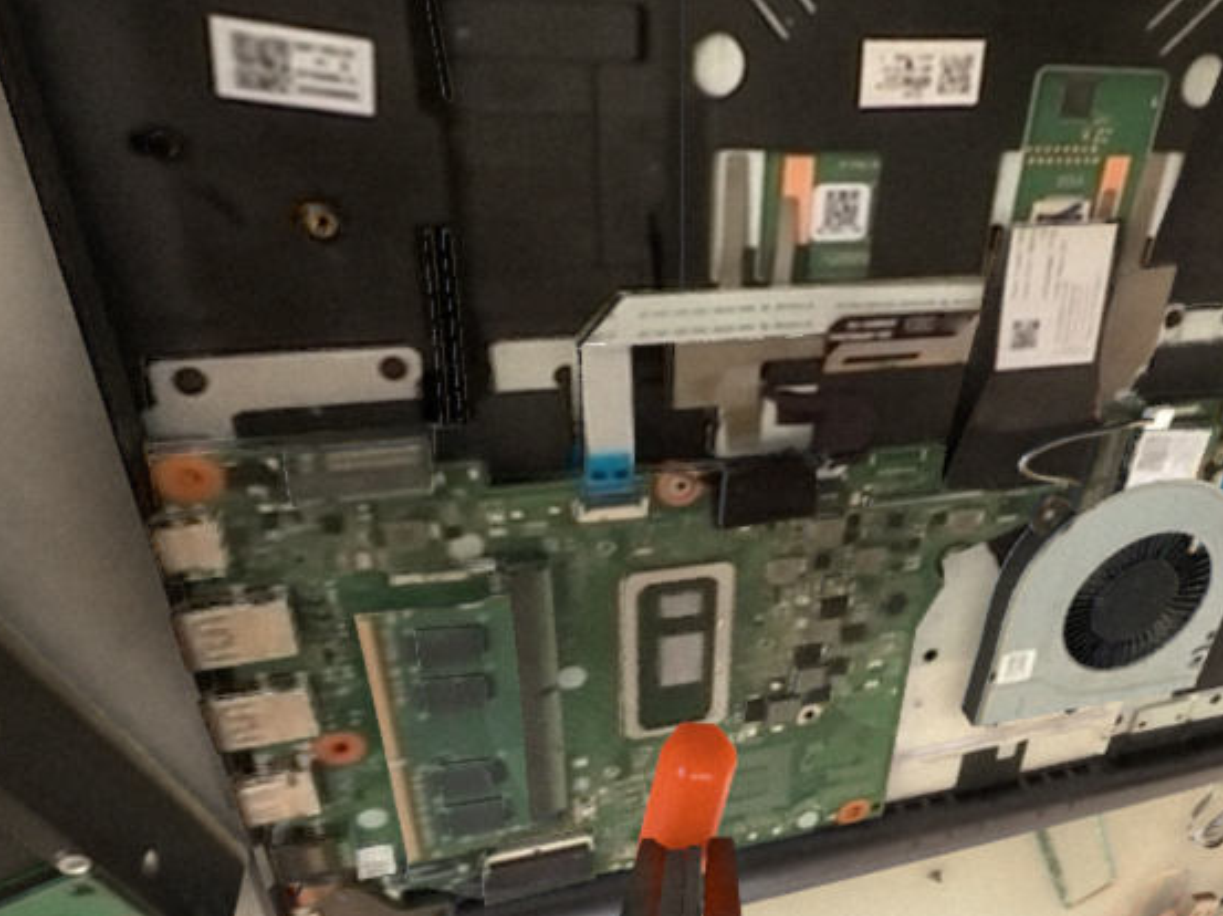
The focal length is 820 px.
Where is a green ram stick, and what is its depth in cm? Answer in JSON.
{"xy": [430, 755], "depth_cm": 16.9}
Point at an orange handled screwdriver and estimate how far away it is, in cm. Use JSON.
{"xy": [706, 755], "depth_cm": 12.1}
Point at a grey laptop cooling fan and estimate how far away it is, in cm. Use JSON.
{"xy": [1122, 638], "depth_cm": 21.6}
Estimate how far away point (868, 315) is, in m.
0.156
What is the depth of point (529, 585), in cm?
15.7
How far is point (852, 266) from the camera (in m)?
0.152
